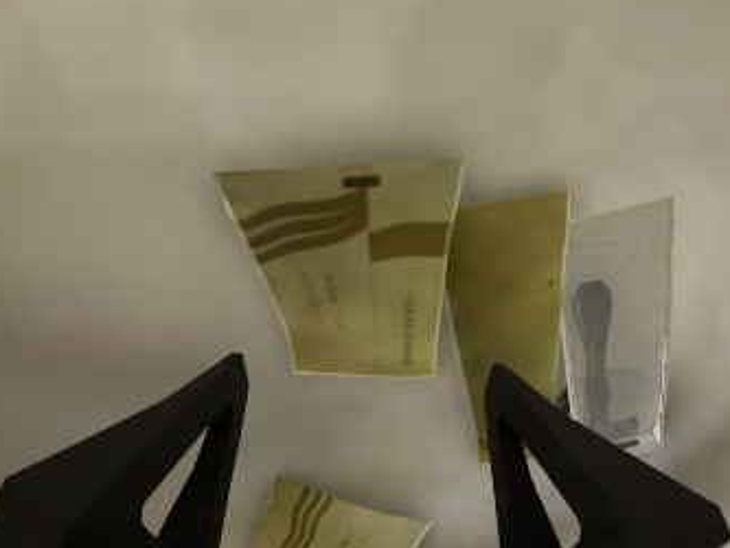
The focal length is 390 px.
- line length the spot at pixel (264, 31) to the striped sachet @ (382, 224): 6 centimetres
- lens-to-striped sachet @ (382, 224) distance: 11 centimetres
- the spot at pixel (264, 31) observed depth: 7 centimetres
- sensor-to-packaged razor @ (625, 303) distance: 12 centimetres
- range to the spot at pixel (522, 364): 14 centimetres
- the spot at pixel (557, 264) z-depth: 12 centimetres
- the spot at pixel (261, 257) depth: 12 centimetres
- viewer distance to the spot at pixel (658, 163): 10 centimetres
